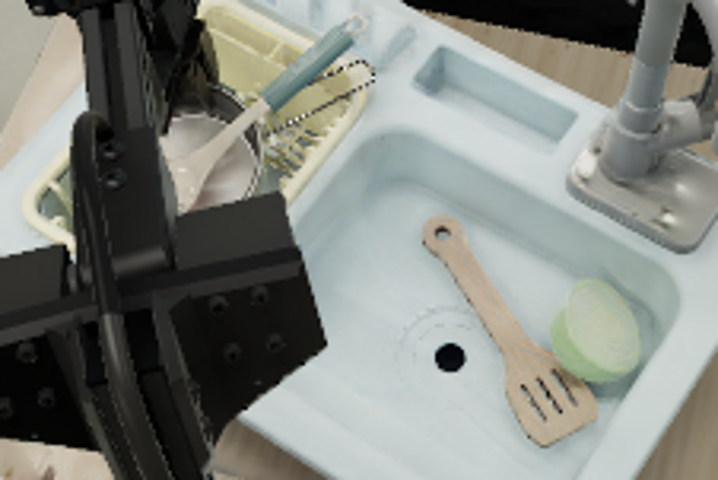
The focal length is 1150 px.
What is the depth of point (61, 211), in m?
0.690
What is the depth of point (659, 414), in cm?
58.7
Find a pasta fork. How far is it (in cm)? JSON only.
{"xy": [201, 163], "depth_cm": 65.4}
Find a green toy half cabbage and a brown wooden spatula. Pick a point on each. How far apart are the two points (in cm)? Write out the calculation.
Green toy half cabbage: at (592, 338), depth ≈ 62.8 cm
Brown wooden spatula: at (455, 249), depth ≈ 68.9 cm
Offset in the image plane ≈ 8.8 cm
Depth offset = 68.9 − 62.8 = 6.1 cm
Straight-line distance = √(offset in the image plane² + depth offset²) = √(8.8² + 6.1²) = 10.7 cm
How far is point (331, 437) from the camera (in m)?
0.595
